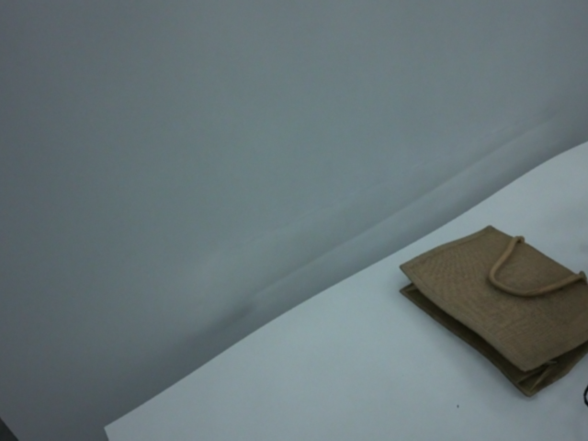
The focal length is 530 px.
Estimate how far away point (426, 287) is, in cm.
109.6
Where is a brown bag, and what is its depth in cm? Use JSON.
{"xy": [485, 288], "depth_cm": 107.2}
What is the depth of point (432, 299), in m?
1.065
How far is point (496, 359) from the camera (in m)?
0.963
